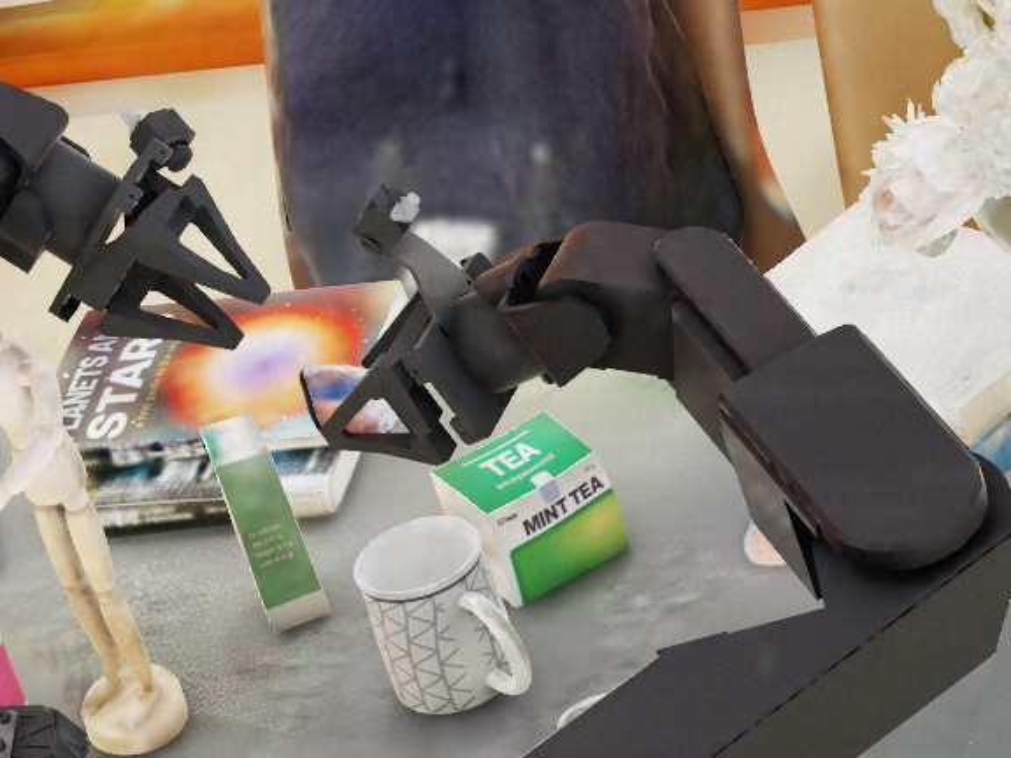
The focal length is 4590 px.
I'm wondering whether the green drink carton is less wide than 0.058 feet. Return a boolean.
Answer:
false
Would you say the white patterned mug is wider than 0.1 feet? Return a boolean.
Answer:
true
